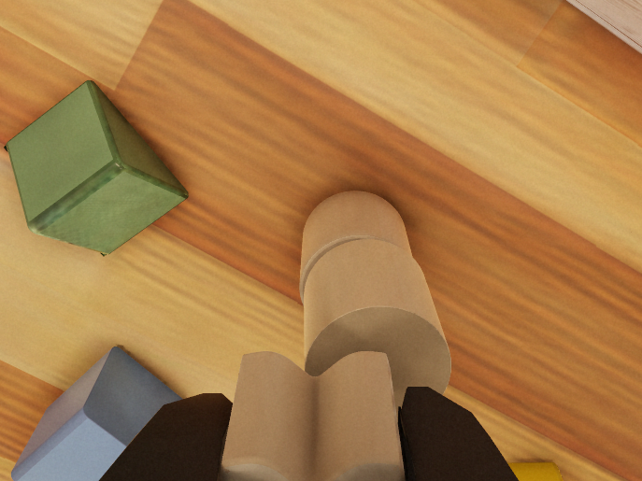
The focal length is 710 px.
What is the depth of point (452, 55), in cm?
18.2
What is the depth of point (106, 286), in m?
0.201
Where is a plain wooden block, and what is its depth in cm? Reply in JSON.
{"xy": [325, 235], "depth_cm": 16.9}
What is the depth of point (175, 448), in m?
0.098
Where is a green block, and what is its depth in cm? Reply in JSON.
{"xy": [86, 199], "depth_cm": 17.3}
